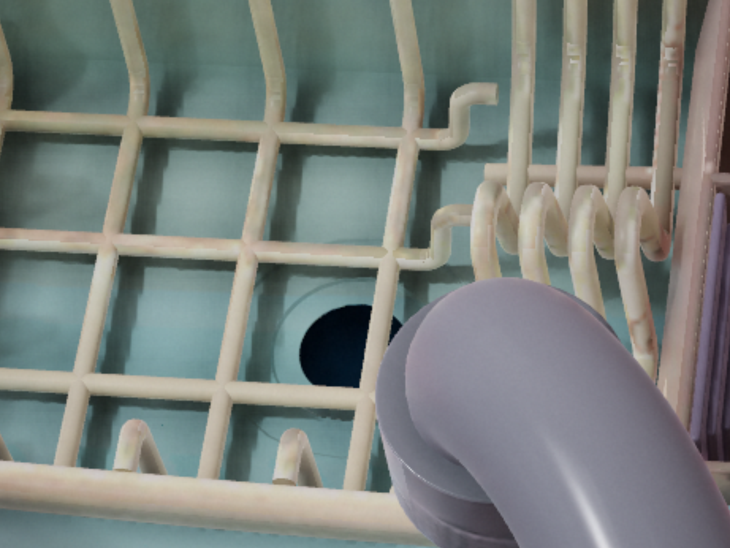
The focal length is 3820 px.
Looking through the camera, the purple utensils located at <718, 347> is about 63.4 cm away.
Looking through the camera, the spot at <505, 100> is about 73.6 cm away.
Looking through the camera, the spot at <467, 355> is about 41.3 cm away.
Looking through the camera, the spot at <34, 122> is about 74.1 cm away.
Looking through the camera, the spot at <187, 130> is about 73.5 cm away.
